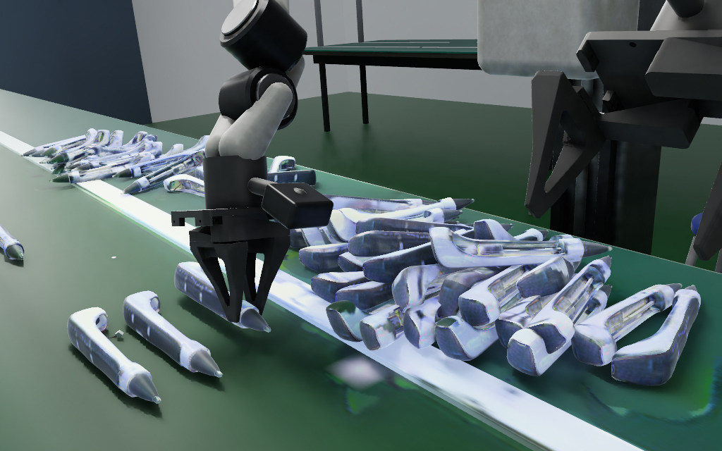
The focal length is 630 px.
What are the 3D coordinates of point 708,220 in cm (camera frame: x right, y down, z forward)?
(15.4, -0.2, 27.7)

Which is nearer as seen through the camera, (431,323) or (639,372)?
(639,372)

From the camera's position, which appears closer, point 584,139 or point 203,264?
point 584,139

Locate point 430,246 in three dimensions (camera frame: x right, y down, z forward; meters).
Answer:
(0.067, 0.021, 0.602)

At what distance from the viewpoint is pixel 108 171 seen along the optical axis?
1.194 m

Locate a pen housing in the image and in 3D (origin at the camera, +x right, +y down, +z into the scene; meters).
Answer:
(87, 177), at (-0.510, -0.089, 1.165)

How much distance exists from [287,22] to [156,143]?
81.3cm

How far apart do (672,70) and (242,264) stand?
1.178 feet

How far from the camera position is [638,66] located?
13.61 inches

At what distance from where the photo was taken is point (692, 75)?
0.967 feet

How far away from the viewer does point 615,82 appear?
14.58 inches

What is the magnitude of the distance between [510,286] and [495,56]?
0.999 feet

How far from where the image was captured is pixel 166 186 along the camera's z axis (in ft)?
3.468

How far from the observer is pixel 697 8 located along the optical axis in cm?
31.4

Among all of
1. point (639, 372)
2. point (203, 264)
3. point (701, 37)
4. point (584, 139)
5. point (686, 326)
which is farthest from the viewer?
point (203, 264)

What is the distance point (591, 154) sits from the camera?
38.0cm

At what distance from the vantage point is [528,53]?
698 millimetres

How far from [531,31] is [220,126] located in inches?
14.16
